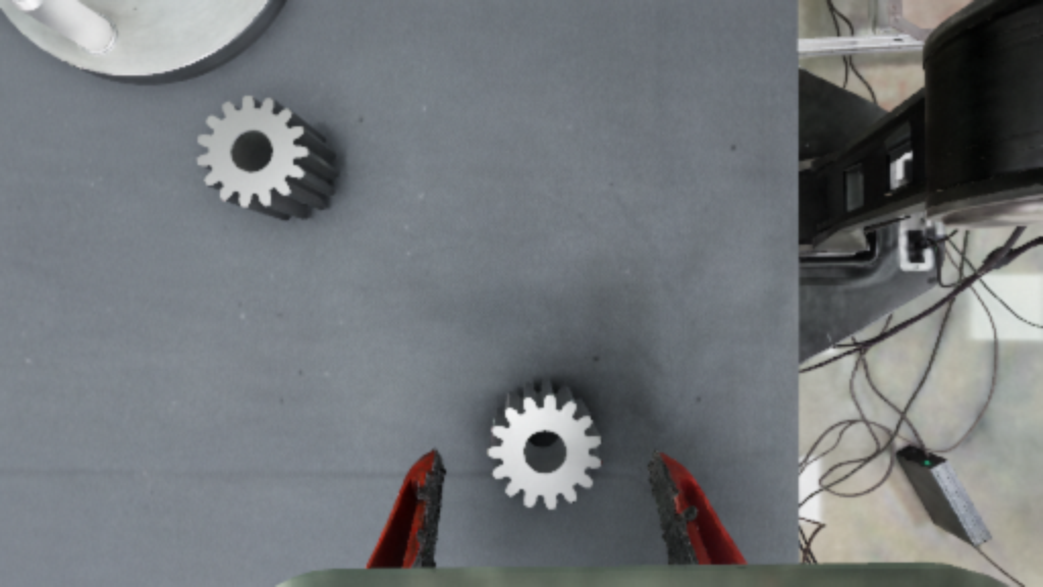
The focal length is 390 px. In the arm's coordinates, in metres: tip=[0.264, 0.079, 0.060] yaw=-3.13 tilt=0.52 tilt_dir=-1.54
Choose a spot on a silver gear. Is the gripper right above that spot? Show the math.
Silver gear: pixel (561, 461)
Going straight down, the gripper lands at: (540, 421)
Offset right in the image ~ 0.007 m
Offset up in the image ~ -0.008 m
Image right, in the arm's axes = (cos(yaw), sin(yaw)) = (cos(-3.13), sin(-3.13)) = (-1.000, -0.012)
Image up, in the arm's axes = (-sin(yaw), cos(yaw)) = (0.012, -1.000)
Move = offset right * image right + offset up * image up = 0.007 * (-1.000, -0.012) + (-0.008) * (0.012, -1.000) = (-0.007, 0.008) m
Goal = tip + move = (0.264, 0.079) + (-0.007, 0.008) = (0.257, 0.087) m
Length of the move = sqrt((-0.007)**2 + 0.008**2) = 0.011 m
Lined up (within 0.02 m)? 0.011 < 0.02, so yes
